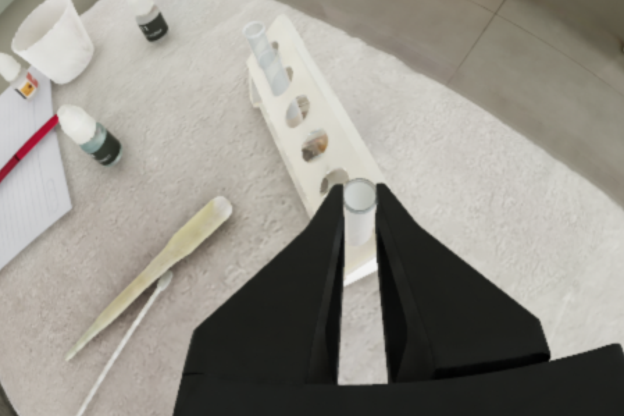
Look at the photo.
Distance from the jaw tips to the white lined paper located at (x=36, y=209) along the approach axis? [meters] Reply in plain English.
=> About 0.047 m along the axis.
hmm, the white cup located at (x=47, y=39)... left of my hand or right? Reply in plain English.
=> Left, I think.
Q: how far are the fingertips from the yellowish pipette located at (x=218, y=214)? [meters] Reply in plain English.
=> Looks like 0.100 m.
